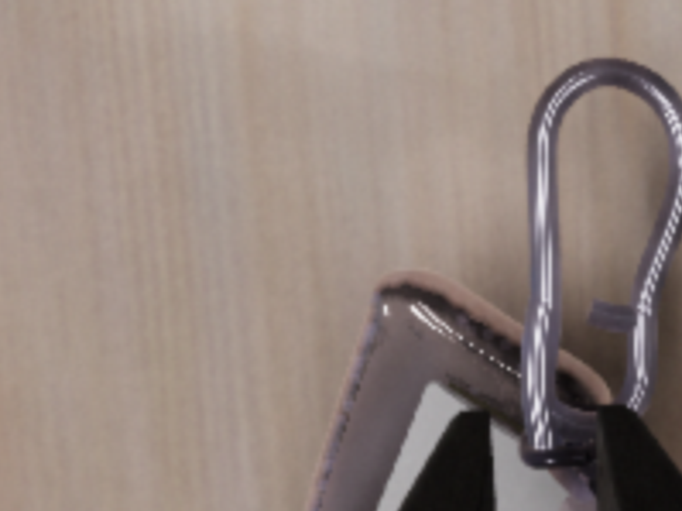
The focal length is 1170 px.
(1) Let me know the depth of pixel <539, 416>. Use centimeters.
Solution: Depth: 13.9 centimeters.
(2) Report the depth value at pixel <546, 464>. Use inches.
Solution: Its depth is about 5.3 inches.
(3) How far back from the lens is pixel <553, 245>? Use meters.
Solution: I'd estimate 0.141 meters.
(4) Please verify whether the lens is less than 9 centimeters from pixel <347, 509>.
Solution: no
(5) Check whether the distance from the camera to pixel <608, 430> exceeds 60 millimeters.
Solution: yes
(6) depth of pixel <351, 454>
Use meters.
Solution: It's 0.174 meters away.
